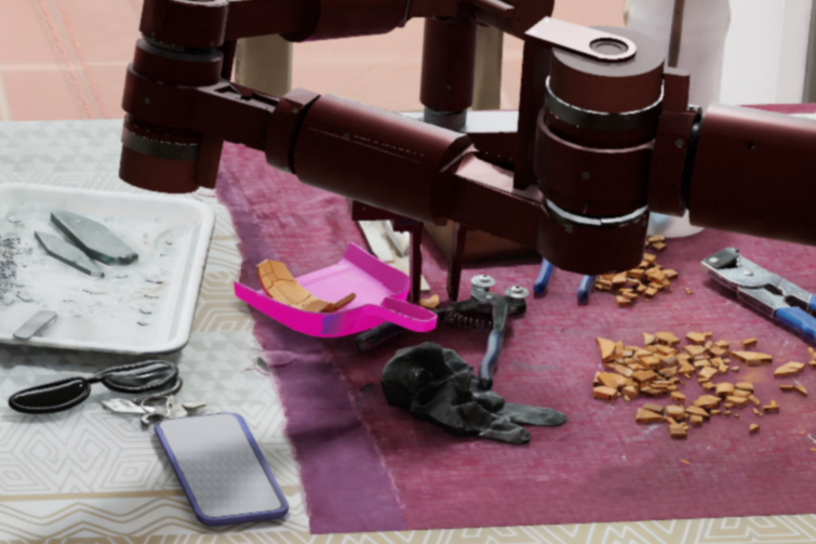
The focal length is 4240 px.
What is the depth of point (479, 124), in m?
3.68
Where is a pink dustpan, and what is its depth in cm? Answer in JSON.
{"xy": [364, 276], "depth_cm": 379.5}
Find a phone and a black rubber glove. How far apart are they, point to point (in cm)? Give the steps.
Phone: pixel (229, 481), depth ≈ 345.0 cm
Black rubber glove: pixel (431, 385), depth ≈ 359.2 cm
Difference across the image ≈ 18.1 cm
Depth difference = 359.2 − 345.0 = 14.2 cm
Straight-line distance = √(difference across the image² + depth difference²) = √(18.1² + 14.2²) = 23.0 cm
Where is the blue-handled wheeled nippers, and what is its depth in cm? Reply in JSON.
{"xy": [491, 306], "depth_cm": 374.8}
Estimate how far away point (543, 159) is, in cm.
314.9
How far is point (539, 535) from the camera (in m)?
3.43
